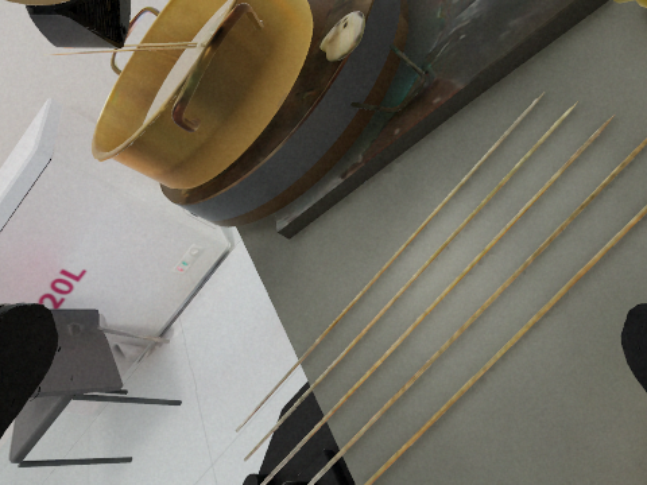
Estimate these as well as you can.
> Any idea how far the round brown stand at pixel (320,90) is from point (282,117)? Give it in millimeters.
50
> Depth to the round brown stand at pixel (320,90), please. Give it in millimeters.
392
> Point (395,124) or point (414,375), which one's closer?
point (414,375)
